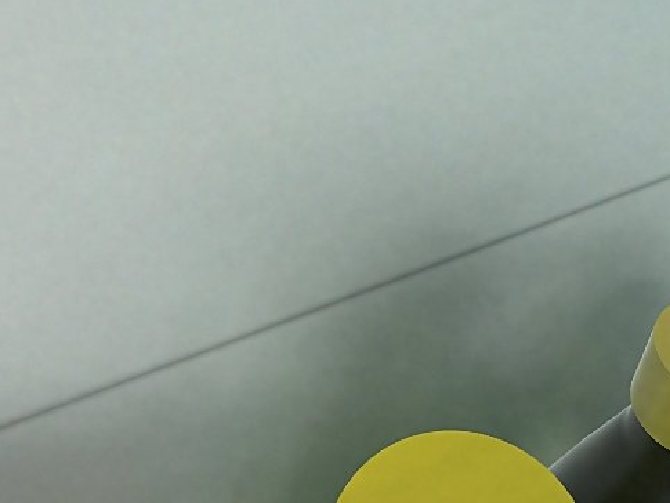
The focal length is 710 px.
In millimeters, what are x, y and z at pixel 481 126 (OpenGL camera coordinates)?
(27, 23, -129)

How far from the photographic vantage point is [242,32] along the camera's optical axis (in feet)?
0.32

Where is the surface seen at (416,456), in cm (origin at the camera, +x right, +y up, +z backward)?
(1.3, -3.1, -10.9)

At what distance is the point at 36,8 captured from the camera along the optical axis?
86 millimetres

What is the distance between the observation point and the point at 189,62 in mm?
98

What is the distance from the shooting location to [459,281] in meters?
0.16

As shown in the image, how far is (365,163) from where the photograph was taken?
4.85 inches

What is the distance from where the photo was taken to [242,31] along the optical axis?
98mm

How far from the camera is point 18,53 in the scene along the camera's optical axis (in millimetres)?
89

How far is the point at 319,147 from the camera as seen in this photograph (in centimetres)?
11.7

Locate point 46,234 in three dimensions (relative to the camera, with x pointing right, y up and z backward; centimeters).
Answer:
(-4.1, 0.3, -10.7)

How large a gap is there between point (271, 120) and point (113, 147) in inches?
0.91

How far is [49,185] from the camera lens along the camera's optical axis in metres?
0.10
